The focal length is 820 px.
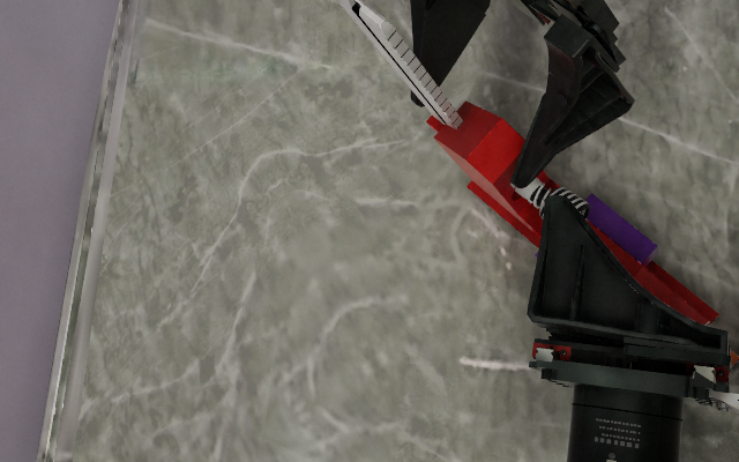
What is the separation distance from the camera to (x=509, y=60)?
2.001ft

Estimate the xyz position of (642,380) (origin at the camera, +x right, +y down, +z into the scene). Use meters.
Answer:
(0.137, 0.075, 0.413)

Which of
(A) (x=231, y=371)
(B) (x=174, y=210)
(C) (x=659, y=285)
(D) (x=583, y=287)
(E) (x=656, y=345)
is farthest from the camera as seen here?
(B) (x=174, y=210)

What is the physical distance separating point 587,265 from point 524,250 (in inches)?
4.75

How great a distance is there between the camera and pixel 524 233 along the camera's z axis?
0.573 meters

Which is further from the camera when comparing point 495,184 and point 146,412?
point 146,412

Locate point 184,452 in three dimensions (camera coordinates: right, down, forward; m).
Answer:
(-0.144, 0.172, 0.639)

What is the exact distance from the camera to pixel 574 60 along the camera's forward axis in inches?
14.49

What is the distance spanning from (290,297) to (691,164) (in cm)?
30.3

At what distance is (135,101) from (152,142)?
0.150 feet

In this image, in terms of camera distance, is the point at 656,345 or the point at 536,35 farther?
the point at 536,35

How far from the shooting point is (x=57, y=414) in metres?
0.711

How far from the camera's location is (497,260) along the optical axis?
58.3 centimetres

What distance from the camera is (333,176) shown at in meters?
0.642

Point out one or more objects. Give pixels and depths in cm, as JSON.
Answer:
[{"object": "notched strip", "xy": [383, 30], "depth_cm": 35.5}, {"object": "purple block", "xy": [626, 233], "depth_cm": 52.5}]

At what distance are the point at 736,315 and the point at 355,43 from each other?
346mm

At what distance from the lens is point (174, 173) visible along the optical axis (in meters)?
0.695

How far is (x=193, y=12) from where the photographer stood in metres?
0.723
